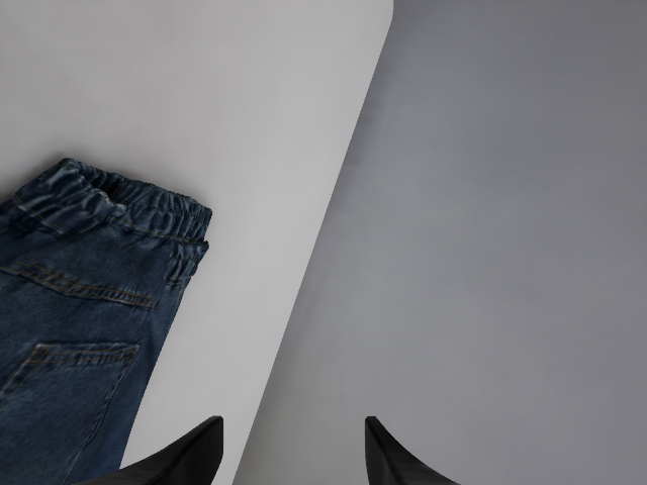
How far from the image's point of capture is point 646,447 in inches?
15.86

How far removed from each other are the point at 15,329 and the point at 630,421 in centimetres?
69.0

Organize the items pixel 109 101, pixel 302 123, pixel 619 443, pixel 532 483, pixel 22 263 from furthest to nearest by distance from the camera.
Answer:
1. pixel 532 483
2. pixel 619 443
3. pixel 302 123
4. pixel 109 101
5. pixel 22 263

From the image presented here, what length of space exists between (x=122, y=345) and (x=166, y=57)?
22.3 cm

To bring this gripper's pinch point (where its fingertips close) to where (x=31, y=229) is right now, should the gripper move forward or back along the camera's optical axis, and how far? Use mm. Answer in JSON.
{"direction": "forward", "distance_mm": 21}

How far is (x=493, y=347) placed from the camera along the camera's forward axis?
1.566ft

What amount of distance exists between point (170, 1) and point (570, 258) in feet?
1.857

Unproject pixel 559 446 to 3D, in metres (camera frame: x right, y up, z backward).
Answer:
(0.365, -0.315, -0.444)

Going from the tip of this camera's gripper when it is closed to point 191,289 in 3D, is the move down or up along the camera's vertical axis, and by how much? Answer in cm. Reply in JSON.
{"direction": "up", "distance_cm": 4.5}

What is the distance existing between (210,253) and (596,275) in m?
0.537

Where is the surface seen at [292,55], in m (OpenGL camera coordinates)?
(-0.035, 0.213, -0.326)

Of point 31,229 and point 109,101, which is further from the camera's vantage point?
point 109,101

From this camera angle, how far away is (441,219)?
0.506 meters

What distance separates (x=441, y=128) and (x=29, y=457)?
610 millimetres

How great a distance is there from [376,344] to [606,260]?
1.245 ft

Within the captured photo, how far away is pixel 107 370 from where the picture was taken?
22.3cm

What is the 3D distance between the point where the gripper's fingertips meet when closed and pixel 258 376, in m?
0.450

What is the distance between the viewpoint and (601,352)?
42.1 cm

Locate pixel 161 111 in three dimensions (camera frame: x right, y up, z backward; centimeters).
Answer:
(-12.6, 10.1, -22.2)

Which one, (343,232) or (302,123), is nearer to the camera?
(302,123)

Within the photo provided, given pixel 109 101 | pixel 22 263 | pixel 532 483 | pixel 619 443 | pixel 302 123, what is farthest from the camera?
pixel 532 483

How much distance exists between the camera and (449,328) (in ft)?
1.657

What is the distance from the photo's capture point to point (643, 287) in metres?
0.400

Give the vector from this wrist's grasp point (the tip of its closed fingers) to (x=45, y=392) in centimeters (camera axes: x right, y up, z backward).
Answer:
(-16.0, 0.3, -4.0)

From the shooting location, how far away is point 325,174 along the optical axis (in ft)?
1.625

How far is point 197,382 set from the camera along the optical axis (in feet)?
1.267

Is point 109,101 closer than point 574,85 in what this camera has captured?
Yes
